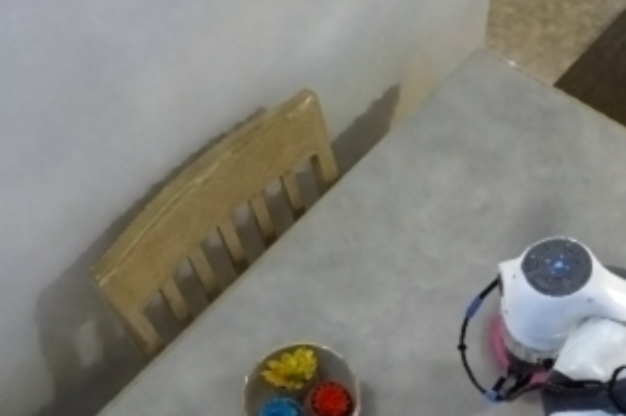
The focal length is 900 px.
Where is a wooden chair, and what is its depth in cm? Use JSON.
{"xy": [143, 266], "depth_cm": 118.9}
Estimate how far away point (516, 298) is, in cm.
93.0
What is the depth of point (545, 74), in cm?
258.3
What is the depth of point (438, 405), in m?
1.22
